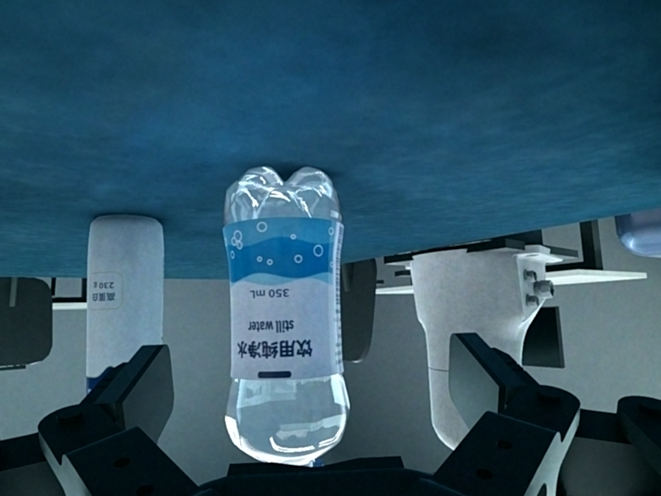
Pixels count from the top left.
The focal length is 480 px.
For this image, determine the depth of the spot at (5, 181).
Around 9.3 inches.
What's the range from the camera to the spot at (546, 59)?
Around 5.6 inches.
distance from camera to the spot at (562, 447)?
Around 3.5 inches.
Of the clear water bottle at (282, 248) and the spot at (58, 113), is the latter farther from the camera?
No.
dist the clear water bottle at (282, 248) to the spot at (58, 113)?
Around 4.0 inches.
